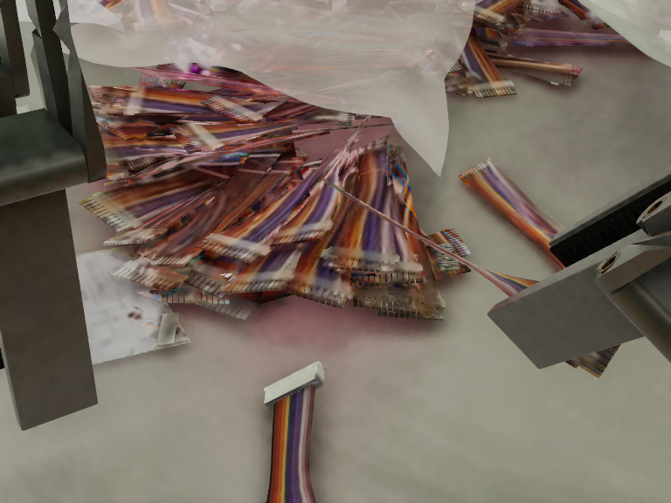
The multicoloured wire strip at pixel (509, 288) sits 0.303 m from the camera.
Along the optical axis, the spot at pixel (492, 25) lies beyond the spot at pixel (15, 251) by 0.340 m.
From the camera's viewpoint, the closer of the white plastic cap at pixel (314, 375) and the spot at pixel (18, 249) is the spot at pixel (18, 249).
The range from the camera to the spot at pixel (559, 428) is 0.353 m.
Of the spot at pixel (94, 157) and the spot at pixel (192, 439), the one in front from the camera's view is the spot at pixel (94, 157).
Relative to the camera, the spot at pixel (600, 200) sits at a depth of 0.486 m.
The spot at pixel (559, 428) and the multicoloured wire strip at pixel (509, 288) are 0.074 m apart.
